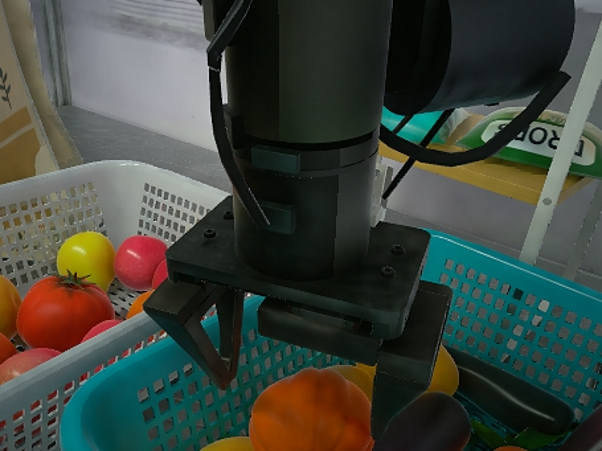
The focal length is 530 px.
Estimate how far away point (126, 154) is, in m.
0.925
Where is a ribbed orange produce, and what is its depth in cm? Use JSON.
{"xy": [320, 423], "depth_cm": 27.8}
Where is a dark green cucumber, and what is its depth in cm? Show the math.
Location: (544, 410)
Endpoints: (490, 416), (511, 374)
Apparent size = sqrt((511 - 490)**2 + (416 - 374)**2) = 47 px
Real size ~ 3.6 cm
Depth = focal length * real size / apparent size = 530 * 3.6 / 47 = 40.6 cm
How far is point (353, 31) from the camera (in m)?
0.161
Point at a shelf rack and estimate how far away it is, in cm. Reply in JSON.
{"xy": [520, 176], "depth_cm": 44.7}
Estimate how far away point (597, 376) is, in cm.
39.7
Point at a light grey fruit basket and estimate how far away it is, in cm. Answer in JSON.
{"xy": [118, 201], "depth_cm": 58.1}
